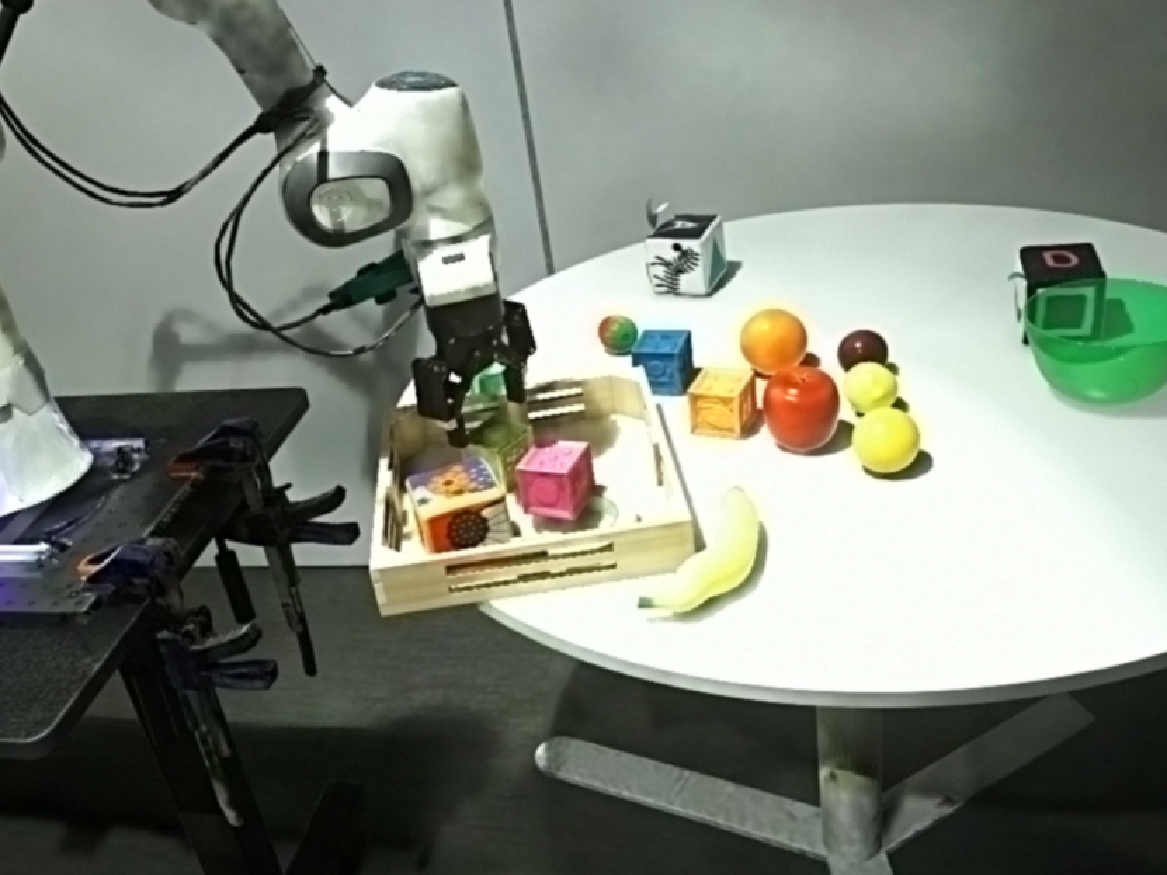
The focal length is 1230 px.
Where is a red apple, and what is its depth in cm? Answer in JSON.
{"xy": [813, 393], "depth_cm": 115.7}
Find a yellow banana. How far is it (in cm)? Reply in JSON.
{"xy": [739, 545], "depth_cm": 102.4}
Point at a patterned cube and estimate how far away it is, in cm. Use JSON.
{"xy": [694, 264], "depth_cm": 151.4}
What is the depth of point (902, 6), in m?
1.68
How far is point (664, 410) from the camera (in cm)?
131.2
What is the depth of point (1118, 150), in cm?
171.0
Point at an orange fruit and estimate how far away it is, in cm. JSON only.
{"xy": [760, 339], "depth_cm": 129.9}
